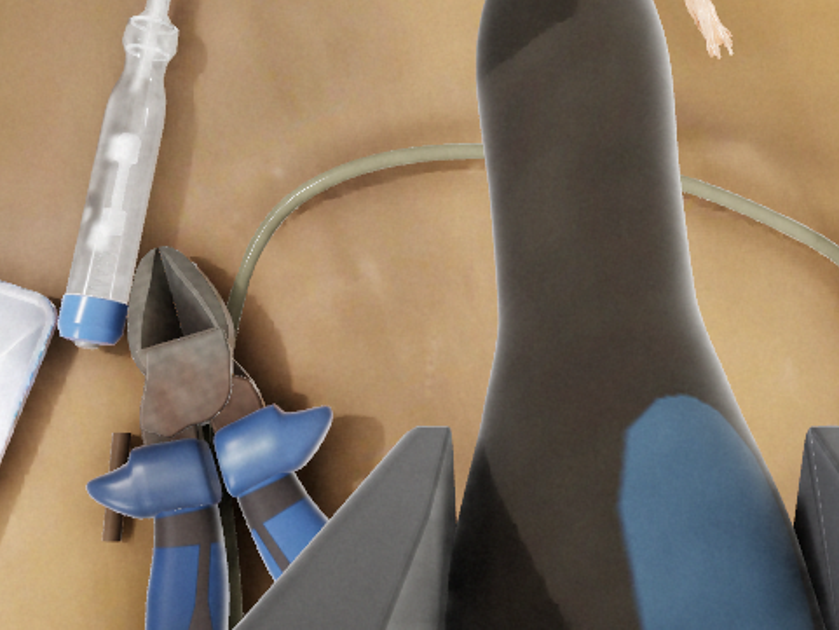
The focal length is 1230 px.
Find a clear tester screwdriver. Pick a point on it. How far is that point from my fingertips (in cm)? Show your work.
Where the fingertips would meet: pixel (626, 492), depth ≈ 9.4 cm
Clear tester screwdriver: pixel (102, 309), depth ≈ 26.2 cm
Ahead = object depth - fingertip depth = 26.2 - 9.4 = 16.8 cm
Right of the fingertips ≈ -10.1 cm
Down from the fingertips ≈ 0.0 cm
Total distance = √(ahead² + right² + down²) = √(16.8² + (-10.1)² + 0.0²) = 19.6 cm
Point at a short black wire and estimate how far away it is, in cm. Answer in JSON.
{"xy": [702, 14], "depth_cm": 24.4}
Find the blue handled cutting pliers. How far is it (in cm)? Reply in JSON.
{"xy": [192, 578], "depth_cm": 24.8}
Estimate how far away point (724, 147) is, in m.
0.302
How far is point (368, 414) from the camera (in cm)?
28.0
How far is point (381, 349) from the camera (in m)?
0.282
